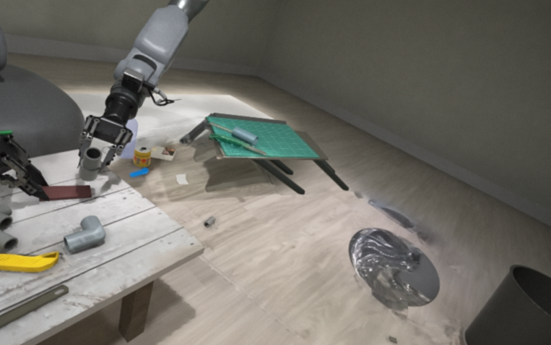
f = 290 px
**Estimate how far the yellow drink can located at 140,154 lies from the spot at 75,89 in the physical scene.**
Around 2.6 feet

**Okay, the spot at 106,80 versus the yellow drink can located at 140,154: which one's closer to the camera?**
The yellow drink can located at 140,154

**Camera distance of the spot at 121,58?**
Around 7.1 feet

